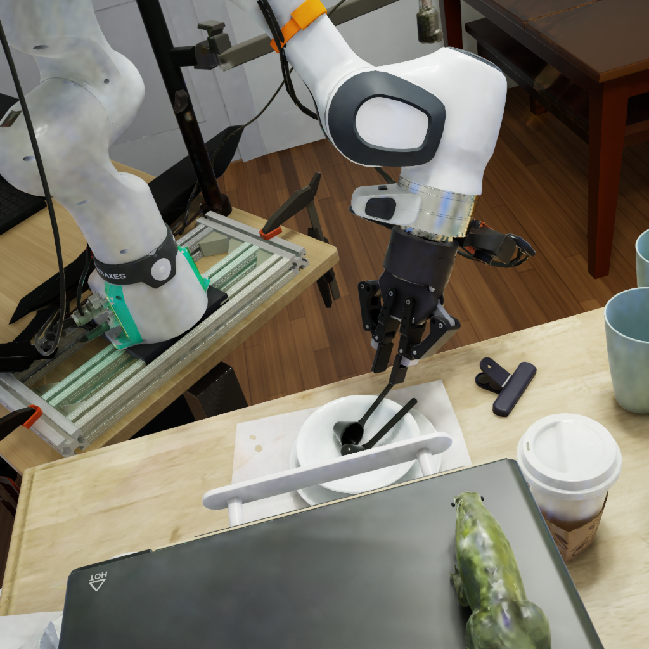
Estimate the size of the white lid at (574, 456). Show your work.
True size ~ 9.0 cm
Edge pixels: (516, 456), (621, 456)
Apparent size = 621 - 516 = 105 px
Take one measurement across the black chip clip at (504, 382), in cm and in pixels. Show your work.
True size ~ 5.9 cm
Edge pixels: (479, 366), (522, 394)
Apparent size = sqrt((522 - 479)**2 + (394 - 366)**2) = 51 px
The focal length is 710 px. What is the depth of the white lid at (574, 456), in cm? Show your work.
Distance = focal length * true size / apparent size = 710 * 9.0 / 105 = 60.9 cm
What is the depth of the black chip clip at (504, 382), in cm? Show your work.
Distance = focal length * true size / apparent size = 710 * 5.9 / 51 = 82.1 cm
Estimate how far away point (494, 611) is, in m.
0.397
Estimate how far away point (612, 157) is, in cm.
201.1
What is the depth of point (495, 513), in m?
0.505
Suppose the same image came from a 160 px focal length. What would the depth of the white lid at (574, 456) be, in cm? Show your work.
Distance = focal length * true size / apparent size = 160 * 9.0 / 105 = 13.7 cm
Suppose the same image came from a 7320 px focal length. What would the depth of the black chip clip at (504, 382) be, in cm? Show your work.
Distance = focal length * true size / apparent size = 7320 * 5.9 / 51 = 846.8 cm
